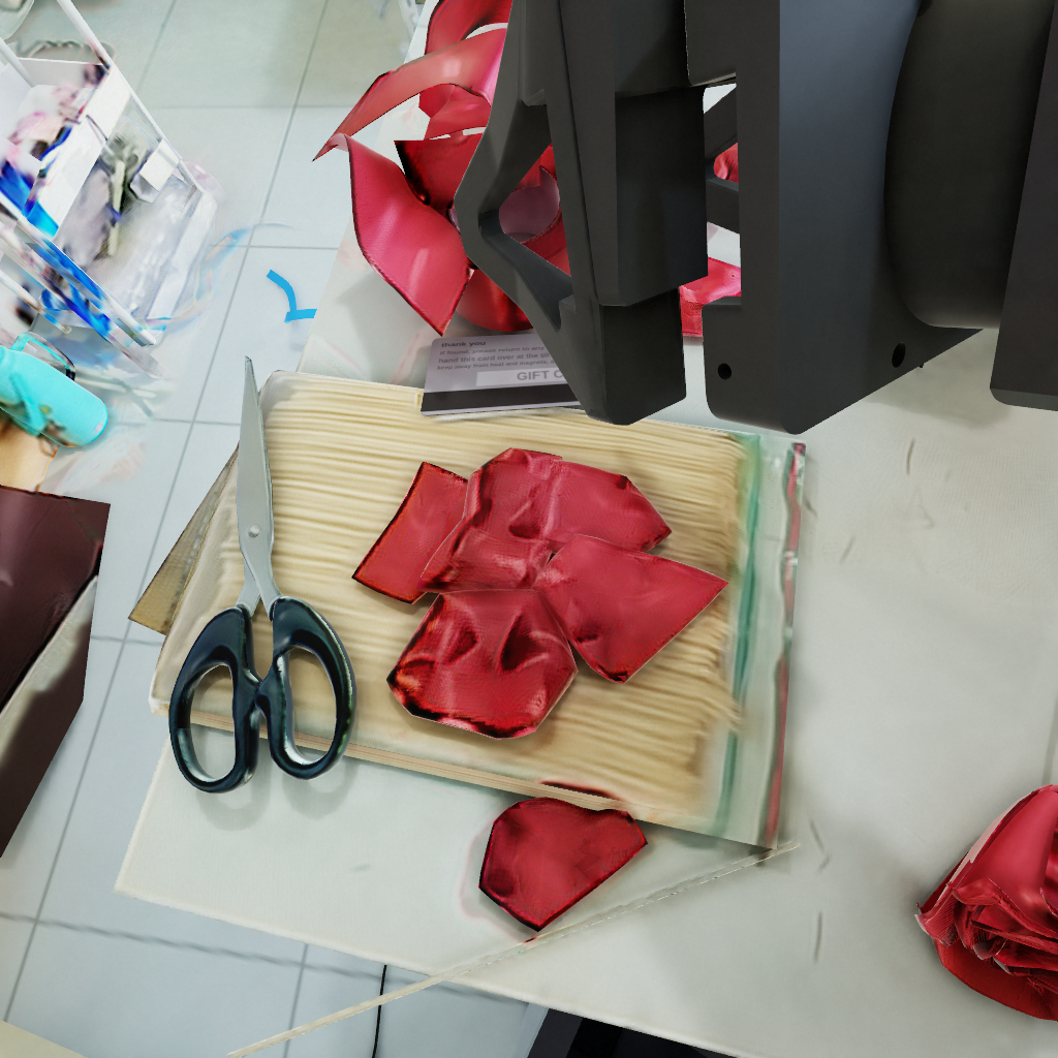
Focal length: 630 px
how wide would u say the red petal at pixel x=532, y=861 is
Measure in meters. Tell me briefly.
0.049 meters wide.

Who's closer to the camera, the black handled scissors or the red petal at pixel x=532, y=861? Tell me briefly.
The nearer one is the red petal.

Give the depth of the bamboo skewer at pixel x=366, y=1004 relative to the camera. Measure in meters. Tell me briefly.
I'd estimate 0.220 meters.

